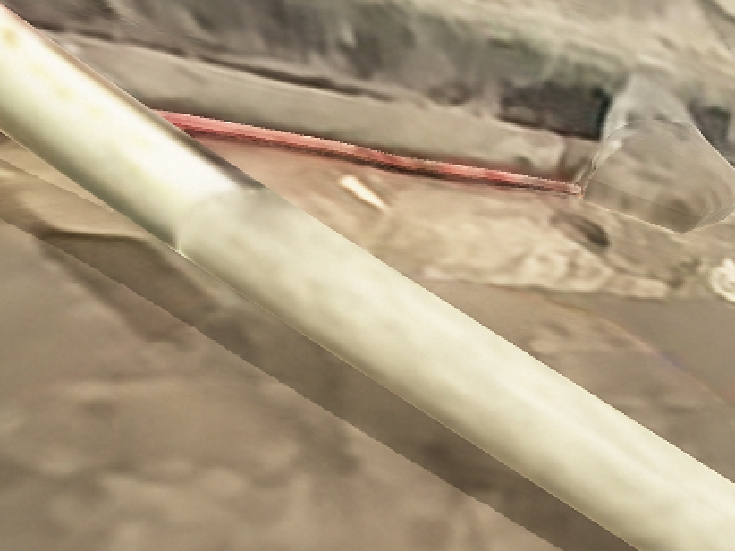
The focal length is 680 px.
Between the thin red cable @ (460, 170) and pixel (274, 306), the object deeper in the scene is the thin red cable @ (460, 170).
Judging by eye, pixel (58, 211) is 293 mm from the camera.
The distance from the camera to pixel (135, 435) is 215 mm.
From where the picture was taken, pixel (560, 489) is about 209 mm away.
Seen from the camera, of pixel (594, 372) and pixel (324, 542) the further one is pixel (594, 372).
The segment joining the thin red cable @ (460, 170) and pixel (274, 306) has a length of 276 mm.
